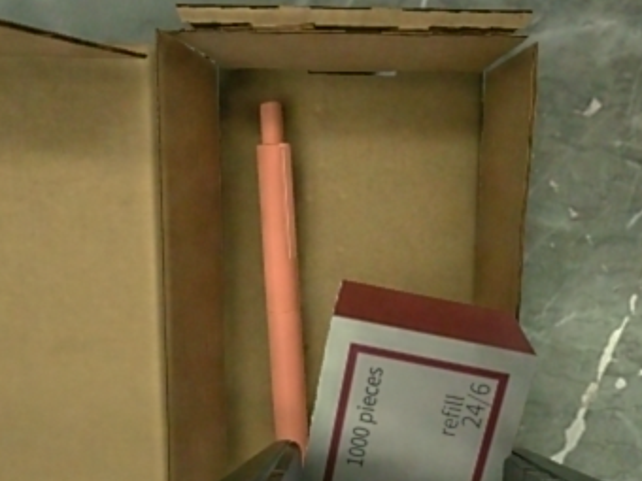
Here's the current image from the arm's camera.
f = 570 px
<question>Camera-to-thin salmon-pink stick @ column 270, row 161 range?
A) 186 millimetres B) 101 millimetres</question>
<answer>A</answer>
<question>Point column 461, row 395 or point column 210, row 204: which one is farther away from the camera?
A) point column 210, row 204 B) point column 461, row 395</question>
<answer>A</answer>
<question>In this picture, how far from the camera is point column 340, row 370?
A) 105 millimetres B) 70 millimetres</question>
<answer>A</answer>
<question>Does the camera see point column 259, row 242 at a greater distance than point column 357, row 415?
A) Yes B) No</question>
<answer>A</answer>
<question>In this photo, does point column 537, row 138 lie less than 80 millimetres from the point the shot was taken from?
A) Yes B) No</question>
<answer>B</answer>
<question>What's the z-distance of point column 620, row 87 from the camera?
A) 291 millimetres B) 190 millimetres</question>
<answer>B</answer>
